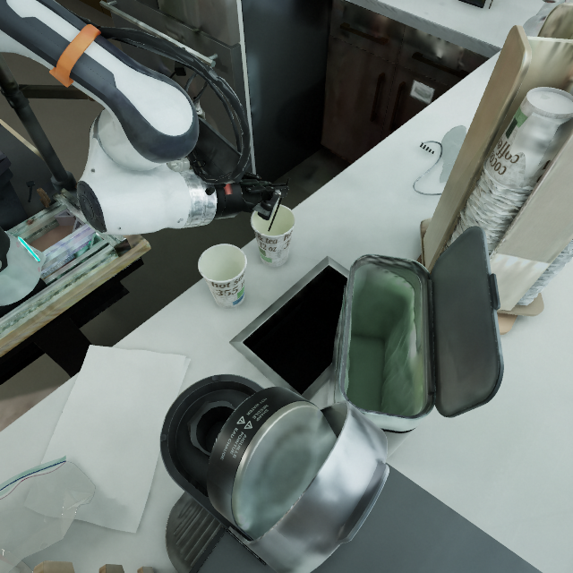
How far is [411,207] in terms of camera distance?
992mm

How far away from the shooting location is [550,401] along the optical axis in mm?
724

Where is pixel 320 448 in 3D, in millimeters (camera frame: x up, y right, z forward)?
(-137, 29, 351)

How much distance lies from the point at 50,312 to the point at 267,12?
4.472ft

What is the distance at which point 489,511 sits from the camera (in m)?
0.628

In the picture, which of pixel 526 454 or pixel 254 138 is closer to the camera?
pixel 526 454

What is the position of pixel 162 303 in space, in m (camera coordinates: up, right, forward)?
(-0.078, -0.555, 1.866)

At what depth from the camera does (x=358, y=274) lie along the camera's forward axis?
0.642 meters

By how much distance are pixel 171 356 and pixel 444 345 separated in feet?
1.578

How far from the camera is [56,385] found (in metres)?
1.651

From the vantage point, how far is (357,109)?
2042 millimetres

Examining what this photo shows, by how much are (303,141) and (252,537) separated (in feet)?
7.222

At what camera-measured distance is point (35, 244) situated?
3.517ft

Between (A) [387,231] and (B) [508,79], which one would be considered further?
(A) [387,231]

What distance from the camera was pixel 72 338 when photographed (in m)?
1.073

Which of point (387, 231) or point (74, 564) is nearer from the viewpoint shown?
point (74, 564)

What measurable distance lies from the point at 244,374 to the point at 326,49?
1789mm

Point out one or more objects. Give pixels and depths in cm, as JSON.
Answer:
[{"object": "white rectangular sheet", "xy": [104, 443], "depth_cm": 68.4}, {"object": "coffee pod bin", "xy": [446, 348], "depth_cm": 51.5}, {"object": "coffee cup", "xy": [229, 283], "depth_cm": 74.5}]
